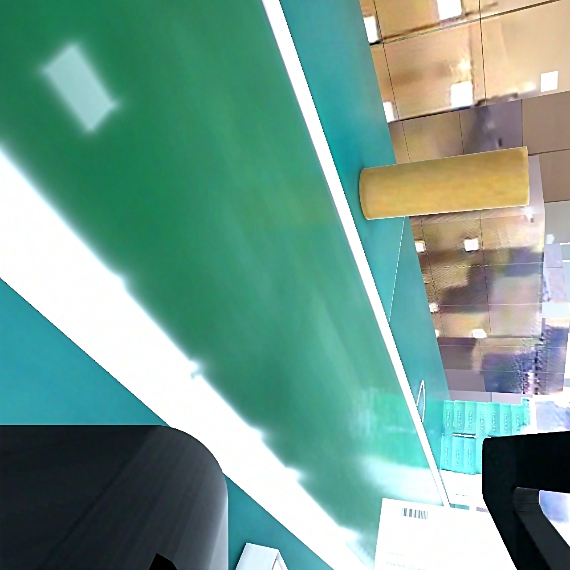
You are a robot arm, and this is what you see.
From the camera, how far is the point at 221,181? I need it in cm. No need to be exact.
43cm
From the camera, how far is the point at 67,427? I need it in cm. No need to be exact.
4cm
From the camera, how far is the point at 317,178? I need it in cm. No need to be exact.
65cm
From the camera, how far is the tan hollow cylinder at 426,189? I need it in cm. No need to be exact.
78cm
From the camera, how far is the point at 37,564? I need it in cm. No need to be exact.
2cm
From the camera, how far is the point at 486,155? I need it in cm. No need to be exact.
76cm
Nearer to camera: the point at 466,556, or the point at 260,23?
The point at 466,556
